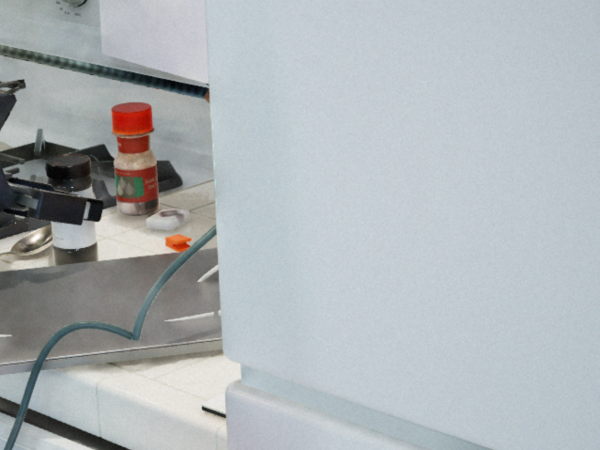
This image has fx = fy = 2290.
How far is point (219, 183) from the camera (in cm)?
144.0
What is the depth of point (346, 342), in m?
1.391
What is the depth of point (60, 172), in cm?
222.8
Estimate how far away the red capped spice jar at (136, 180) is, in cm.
248.5
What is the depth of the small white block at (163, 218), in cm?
246.6
